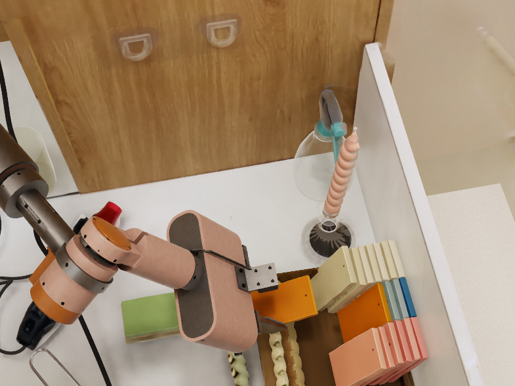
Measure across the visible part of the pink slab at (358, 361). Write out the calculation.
Actual span ≈ 5.2 cm
Endpoints: (348, 341), (367, 379)
Apparent span = √((367 − 348)² + (379 − 341)²) = 42 px
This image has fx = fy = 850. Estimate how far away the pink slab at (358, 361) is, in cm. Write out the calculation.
Distance = focal length × actual span / apparent span = 850 × 5.2 / 42 = 105.2 cm
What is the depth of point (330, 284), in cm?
106.6
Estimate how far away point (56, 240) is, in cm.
81.4
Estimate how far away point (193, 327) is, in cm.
87.8
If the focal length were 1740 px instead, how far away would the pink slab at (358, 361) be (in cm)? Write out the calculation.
Distance = focal length × actual span / apparent span = 1740 × 5.2 / 42 = 215.4 cm
